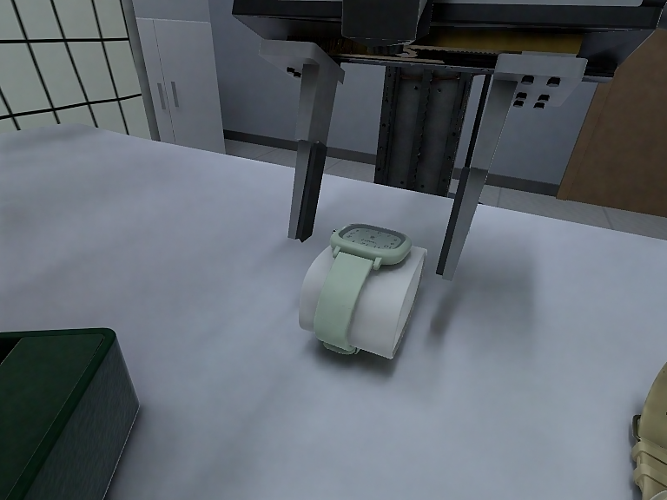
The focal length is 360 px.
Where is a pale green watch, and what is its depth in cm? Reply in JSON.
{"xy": [347, 274], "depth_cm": 14.7}
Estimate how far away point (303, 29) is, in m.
0.16
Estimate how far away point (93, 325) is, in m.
0.18
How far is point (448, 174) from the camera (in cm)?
63.6
